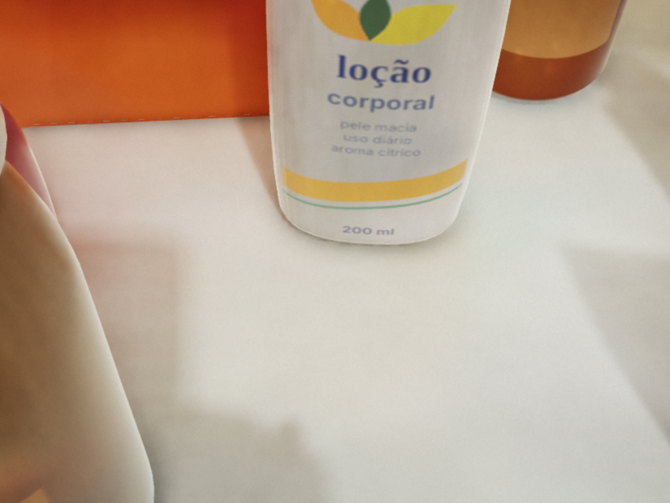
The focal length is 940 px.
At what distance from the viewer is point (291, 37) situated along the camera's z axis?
0.738 ft

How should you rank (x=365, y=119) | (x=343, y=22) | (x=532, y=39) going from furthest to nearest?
(x=532, y=39)
(x=365, y=119)
(x=343, y=22)

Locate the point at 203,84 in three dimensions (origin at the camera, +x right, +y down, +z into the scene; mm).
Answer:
(-43, -55, 308)

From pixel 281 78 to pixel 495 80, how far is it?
107mm

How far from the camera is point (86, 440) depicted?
0.577 feet

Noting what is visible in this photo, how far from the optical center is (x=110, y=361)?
188mm

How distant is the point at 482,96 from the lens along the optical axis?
242mm

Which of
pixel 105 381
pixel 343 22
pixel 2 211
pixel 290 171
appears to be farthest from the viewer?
pixel 290 171

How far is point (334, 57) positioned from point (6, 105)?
0.445 feet

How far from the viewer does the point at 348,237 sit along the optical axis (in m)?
0.284

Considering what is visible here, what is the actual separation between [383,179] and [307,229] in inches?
1.46

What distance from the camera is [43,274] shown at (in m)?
0.149

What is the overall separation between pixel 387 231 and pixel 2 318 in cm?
15.5

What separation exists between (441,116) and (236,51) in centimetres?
8.9

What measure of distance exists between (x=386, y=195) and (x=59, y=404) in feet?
0.424

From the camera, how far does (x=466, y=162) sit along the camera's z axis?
263 millimetres

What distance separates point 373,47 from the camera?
0.220 meters

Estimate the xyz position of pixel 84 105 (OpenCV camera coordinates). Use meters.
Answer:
(-0.082, -0.048, 0.311)

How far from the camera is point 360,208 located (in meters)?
0.271

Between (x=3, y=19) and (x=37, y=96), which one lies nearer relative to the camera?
(x=3, y=19)

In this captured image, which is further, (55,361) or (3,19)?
(3,19)

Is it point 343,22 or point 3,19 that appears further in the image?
point 3,19

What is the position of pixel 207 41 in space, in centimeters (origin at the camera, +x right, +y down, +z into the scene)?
(-4.0, -6.6, 29.6)
